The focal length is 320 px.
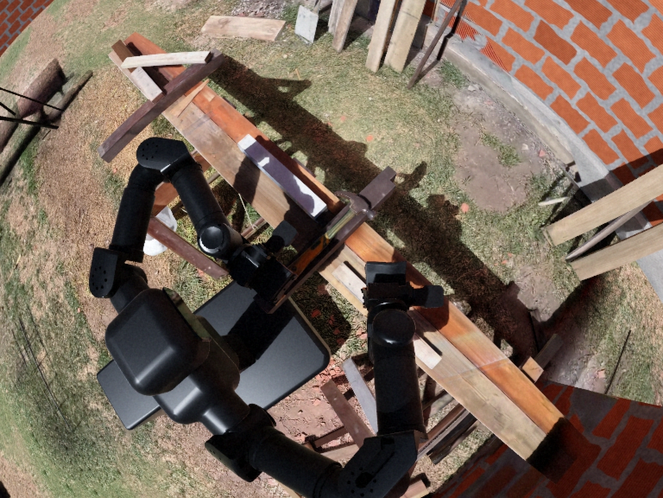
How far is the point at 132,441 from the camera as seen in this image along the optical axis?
58.98 inches

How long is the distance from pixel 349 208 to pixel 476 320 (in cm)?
109.9

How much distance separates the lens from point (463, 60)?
1.772 meters

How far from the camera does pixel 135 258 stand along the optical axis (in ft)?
2.110

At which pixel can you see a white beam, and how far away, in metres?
[320, 207], 0.992 metres

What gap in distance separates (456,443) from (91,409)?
2263 millimetres

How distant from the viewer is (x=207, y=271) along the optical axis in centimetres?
156.2

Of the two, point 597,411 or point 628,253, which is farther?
point 628,253

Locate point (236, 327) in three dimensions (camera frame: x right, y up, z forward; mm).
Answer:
(-433, -354, 1385)

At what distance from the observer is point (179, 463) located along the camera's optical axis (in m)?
1.469

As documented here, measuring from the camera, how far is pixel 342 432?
1475mm

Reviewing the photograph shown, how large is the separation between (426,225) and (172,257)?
1479mm

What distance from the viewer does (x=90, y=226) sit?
1.812 m

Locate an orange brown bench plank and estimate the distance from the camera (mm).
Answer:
[445,320], 961 mm

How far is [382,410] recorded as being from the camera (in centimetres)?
45.5

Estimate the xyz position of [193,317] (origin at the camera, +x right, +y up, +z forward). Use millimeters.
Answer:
(-236, -118, 509)

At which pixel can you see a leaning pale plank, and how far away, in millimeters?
(648,188), 1049 millimeters

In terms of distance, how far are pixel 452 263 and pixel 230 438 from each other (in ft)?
4.820

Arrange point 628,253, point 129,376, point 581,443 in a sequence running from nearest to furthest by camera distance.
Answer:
point 129,376
point 581,443
point 628,253

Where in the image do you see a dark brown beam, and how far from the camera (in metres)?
(207, 65), 1.142 metres

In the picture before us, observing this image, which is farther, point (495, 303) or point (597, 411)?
point (495, 303)
